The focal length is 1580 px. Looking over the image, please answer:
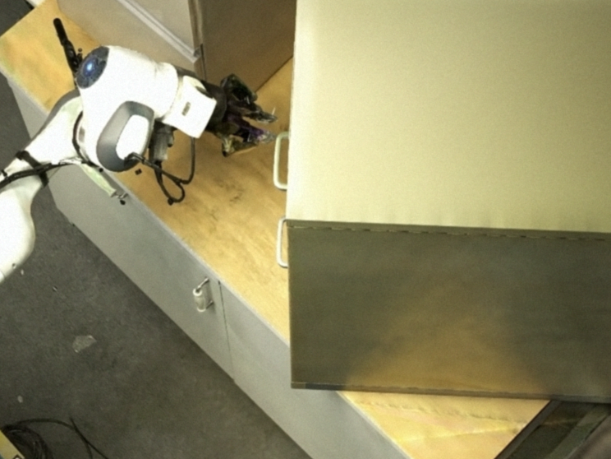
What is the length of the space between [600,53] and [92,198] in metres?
1.487

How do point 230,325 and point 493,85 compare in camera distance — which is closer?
point 493,85

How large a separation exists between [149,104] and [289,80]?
70.3 cm

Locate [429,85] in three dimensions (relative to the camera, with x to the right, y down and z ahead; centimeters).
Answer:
(16.7, -19.4, 212.8)

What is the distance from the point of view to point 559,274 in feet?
7.200

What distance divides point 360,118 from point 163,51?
0.719 m

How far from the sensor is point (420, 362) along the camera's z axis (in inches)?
102.14

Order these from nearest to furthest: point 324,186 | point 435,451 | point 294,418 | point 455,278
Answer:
point 324,186, point 455,278, point 435,451, point 294,418

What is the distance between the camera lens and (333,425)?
3114 millimetres

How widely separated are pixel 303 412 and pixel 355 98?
1256 mm

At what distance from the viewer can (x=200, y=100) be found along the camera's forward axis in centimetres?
233.6

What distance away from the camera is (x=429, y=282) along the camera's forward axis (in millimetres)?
2248

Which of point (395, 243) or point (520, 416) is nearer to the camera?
point (395, 243)

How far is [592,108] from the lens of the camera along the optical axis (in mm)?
2115

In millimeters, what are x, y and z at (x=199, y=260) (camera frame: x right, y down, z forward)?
(-192, 56, 2877)

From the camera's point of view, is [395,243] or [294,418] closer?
[395,243]

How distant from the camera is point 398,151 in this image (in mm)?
2091

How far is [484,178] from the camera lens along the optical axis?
2077 millimetres

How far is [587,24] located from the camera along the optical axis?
2163 millimetres

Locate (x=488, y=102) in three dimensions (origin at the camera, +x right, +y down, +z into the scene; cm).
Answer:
(24.5, -17.0, 211.8)

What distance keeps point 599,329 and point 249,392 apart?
1.294 metres

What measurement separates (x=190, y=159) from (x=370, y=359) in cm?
58.2

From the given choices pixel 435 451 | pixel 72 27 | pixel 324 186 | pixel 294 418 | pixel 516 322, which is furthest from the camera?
pixel 294 418
